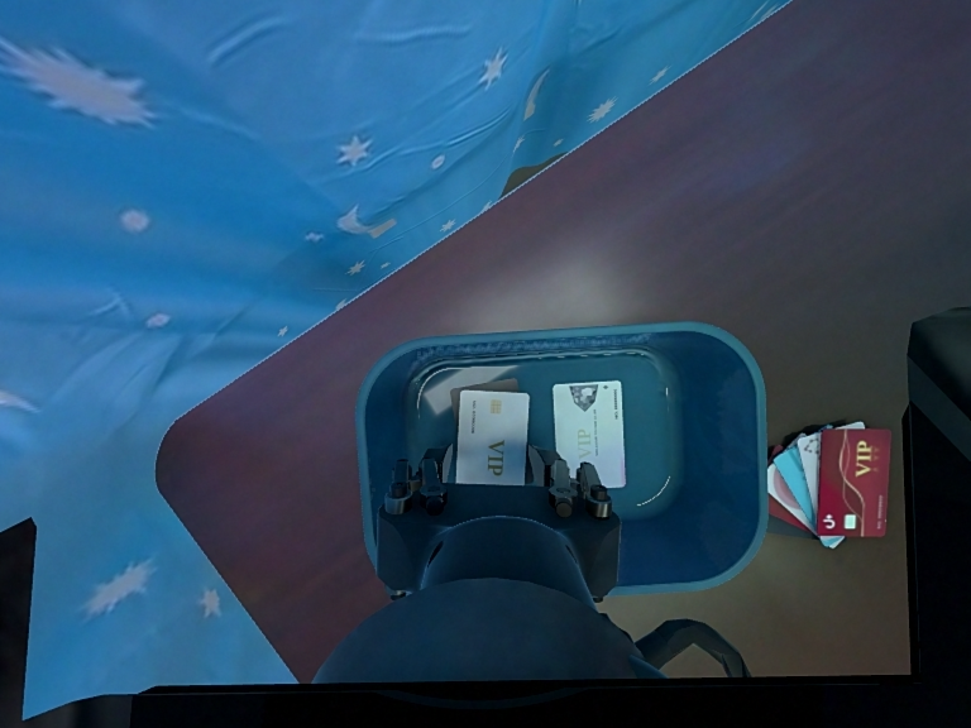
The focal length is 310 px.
For the TCP to aim directly at the white card near (498,422), the required in-plane correction is 7 mm right and 17 mm up.
I need to move sideways to line up with the dark card near (455,394), and the move is 27 mm left.
Along where the gripper points, the separation between its tips and the white card near (498,422) is 8 mm.
Moving straight along its axis, the tool tip reaches the level of the cyan card near (794,472) after 9 mm.
For the fingertips to be even with the spot at (770,292), the arm must advance 20 mm.
In its own frame, the gripper should go toward the cyan card near (794,472) by 243 mm right and 23 mm down.
Counting only the direction the gripper points, the dark card near (455,394) is ahead of the jaw tips by 11 mm.
